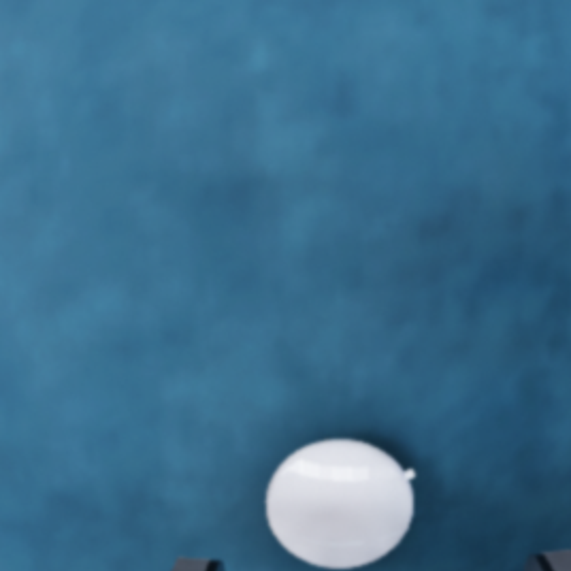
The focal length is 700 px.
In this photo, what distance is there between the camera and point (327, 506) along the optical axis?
13.2cm

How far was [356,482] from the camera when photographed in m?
0.132

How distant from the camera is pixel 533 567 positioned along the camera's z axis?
0.322ft

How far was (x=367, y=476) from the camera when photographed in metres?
0.132

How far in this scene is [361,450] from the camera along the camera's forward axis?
0.435 feet

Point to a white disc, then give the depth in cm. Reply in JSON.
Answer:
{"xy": [331, 497], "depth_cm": 13.2}
